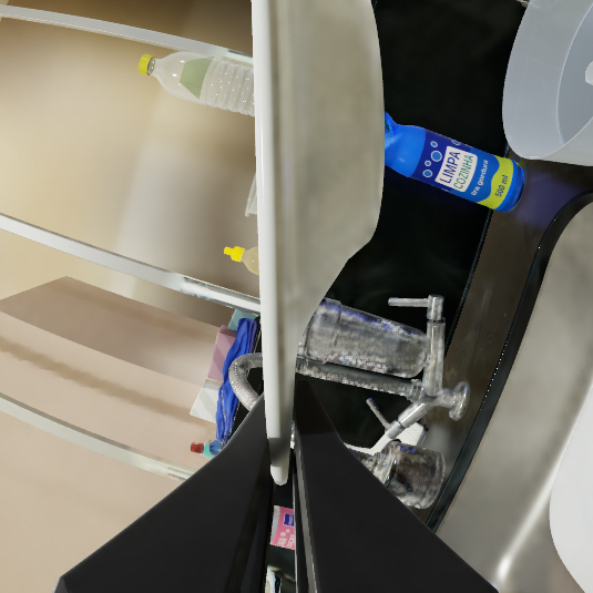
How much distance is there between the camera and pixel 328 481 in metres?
0.066

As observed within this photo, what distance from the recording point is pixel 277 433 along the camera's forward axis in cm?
8.3

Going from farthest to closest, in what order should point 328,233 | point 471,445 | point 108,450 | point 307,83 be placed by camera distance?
point 108,450 > point 471,445 > point 328,233 > point 307,83

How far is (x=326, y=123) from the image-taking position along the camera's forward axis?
0.104 metres

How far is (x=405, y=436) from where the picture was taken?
641 millimetres

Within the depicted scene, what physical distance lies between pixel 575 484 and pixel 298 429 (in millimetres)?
533

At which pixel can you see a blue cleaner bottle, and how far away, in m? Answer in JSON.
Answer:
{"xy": [418, 163], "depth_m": 0.519}

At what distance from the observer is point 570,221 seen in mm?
439

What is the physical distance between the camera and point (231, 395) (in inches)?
27.19

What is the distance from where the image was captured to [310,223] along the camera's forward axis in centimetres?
10.7

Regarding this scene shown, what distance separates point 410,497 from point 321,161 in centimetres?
31.8

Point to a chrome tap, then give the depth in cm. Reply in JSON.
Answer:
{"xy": [379, 348], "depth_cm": 49.9}

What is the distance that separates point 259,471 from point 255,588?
0.035 m

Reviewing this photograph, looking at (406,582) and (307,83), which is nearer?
(406,582)

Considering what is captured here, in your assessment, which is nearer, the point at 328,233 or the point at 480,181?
the point at 328,233

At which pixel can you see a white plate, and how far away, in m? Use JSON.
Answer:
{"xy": [297, 101], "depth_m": 0.091}

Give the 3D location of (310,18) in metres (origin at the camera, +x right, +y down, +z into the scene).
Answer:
(0.003, -0.063, 0.094)

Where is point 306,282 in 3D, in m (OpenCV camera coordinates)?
(0.002, -0.003, 0.114)

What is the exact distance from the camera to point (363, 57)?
4.47 inches

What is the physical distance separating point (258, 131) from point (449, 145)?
514 millimetres
